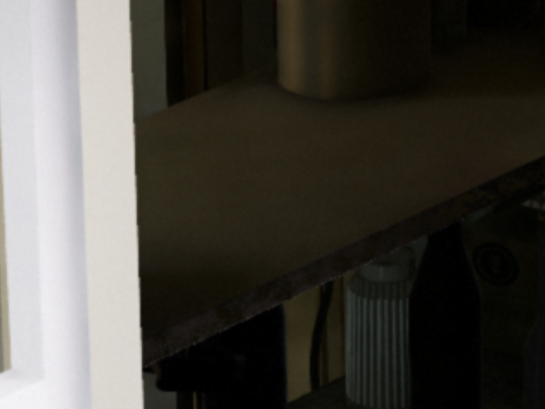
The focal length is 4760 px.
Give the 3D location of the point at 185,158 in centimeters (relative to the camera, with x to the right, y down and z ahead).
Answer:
(-6.5, -3.5, 359.9)

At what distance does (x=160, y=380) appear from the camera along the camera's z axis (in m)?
3.646

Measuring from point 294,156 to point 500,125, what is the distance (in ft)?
0.550

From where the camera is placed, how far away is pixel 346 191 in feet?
11.581

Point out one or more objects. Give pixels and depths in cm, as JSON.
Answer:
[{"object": "dark green bottle", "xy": [457, 318], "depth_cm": 370.2}]

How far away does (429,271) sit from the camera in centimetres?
370.0

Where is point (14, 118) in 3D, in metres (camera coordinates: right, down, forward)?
(-0.164, -0.054, 3.023)

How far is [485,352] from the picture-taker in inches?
156.97

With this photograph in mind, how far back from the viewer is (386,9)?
3.679 metres

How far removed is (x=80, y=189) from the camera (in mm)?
3063

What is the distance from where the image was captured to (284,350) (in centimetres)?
373.7

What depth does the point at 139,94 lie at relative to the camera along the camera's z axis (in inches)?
147.99
